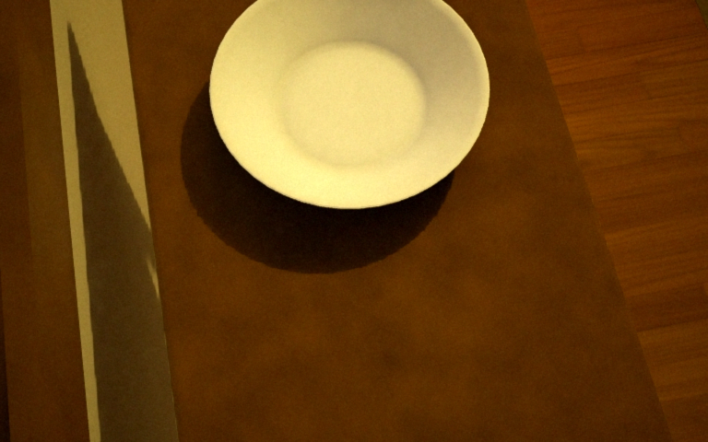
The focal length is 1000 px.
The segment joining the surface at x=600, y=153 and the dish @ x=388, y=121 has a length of nine hundred thirty-seven millimetres.
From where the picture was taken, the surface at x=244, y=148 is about six hundred nineteen millimetres away.
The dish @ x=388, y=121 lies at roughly six hundred fifty-six millimetres from the camera.
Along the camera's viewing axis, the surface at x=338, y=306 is six hundred nine millimetres out.
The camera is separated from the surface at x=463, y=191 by six hundred forty-two millimetres.
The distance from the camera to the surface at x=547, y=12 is one thousand six hundred thirty-three millimetres.
